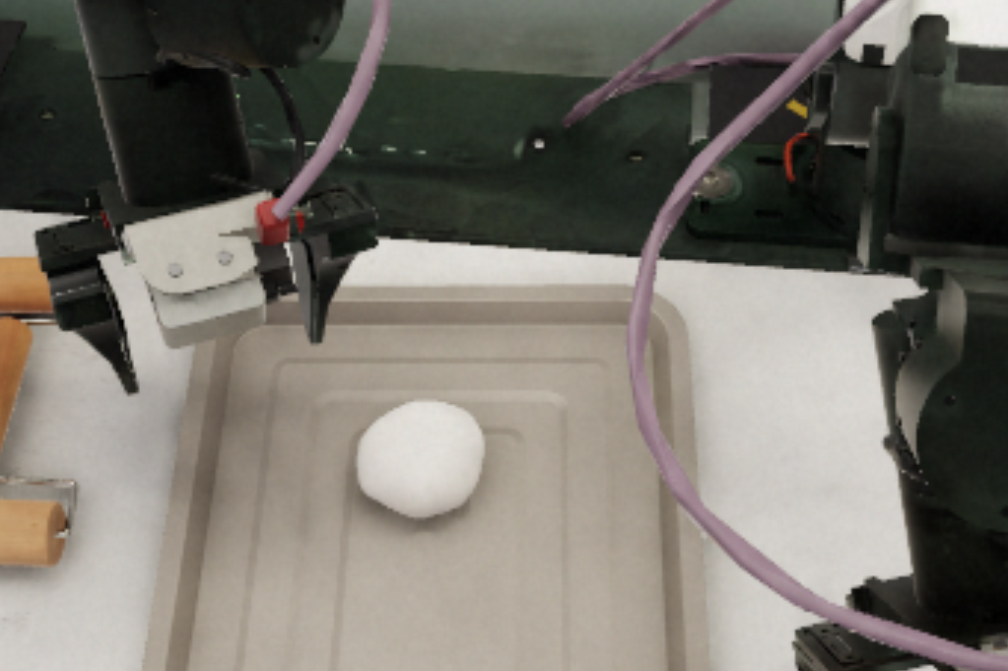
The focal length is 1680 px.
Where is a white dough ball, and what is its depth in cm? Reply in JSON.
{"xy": [406, 444], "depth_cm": 81.1}
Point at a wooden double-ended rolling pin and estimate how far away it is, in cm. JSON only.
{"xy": [33, 524], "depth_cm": 79.8}
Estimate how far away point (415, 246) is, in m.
0.940
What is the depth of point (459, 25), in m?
1.049
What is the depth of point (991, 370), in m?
0.499
